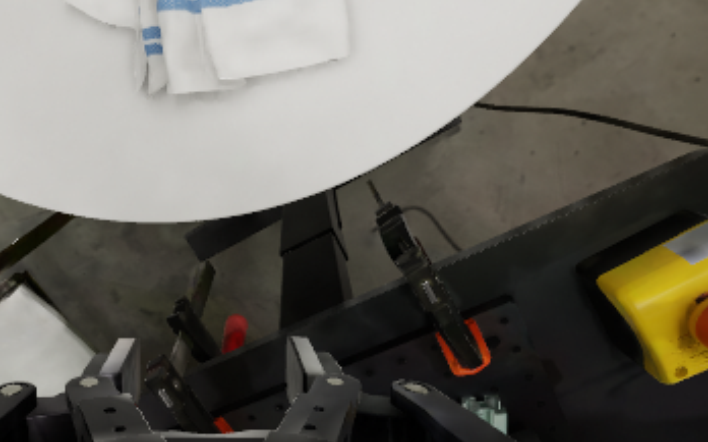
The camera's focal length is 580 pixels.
- whats closer to the camera the yellow emergency stop box @ (650, 288) or point (74, 188)
= yellow emergency stop box @ (650, 288)
- Check which of point (342, 56) and point (82, 296) is farther from the camera.
= point (82, 296)
- In this picture, how far from the camera is point (210, 436), in inches? Just the number.
= 4.6
- Determine whether point (495, 282) is positioned at a distance of less than 8 inches from the camera.
= no
- Let me know the depth of point (637, 394). (in inches) Just the number.
= 19.1
- Please give distance of point (210, 436) from the yellow emergency stop box @ (650, 288). (in inches) Just the number.
= 13.5
- Where along the depth axis is point (121, 170), counting from the camera, in inches? Just the number.
= 21.2
